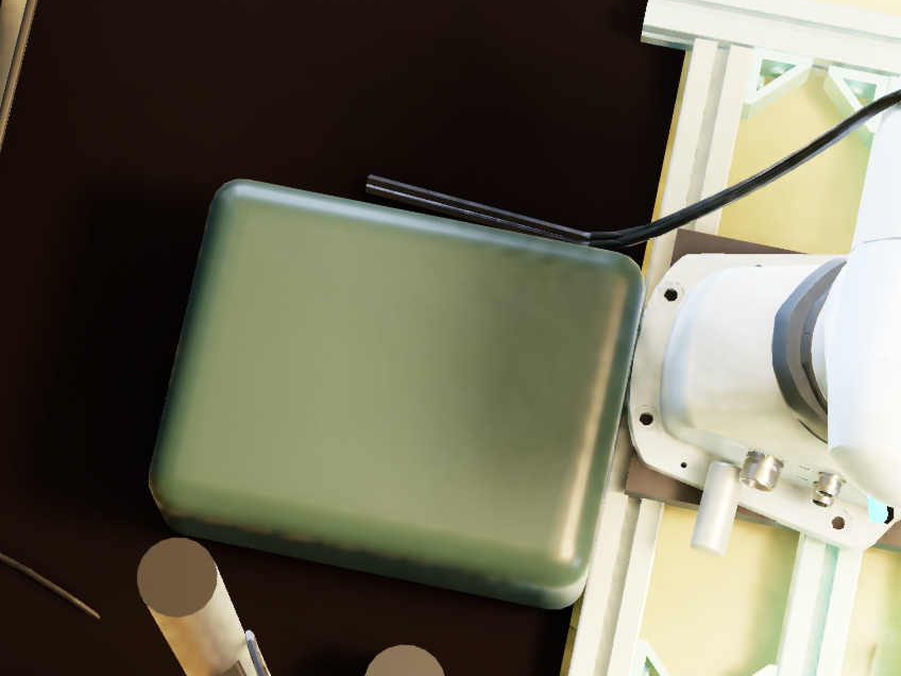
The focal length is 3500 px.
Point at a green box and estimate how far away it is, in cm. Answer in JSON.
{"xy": [429, 424], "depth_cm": 208.5}
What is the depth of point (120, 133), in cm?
226.1
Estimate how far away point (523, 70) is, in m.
2.262
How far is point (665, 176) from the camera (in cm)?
224.5
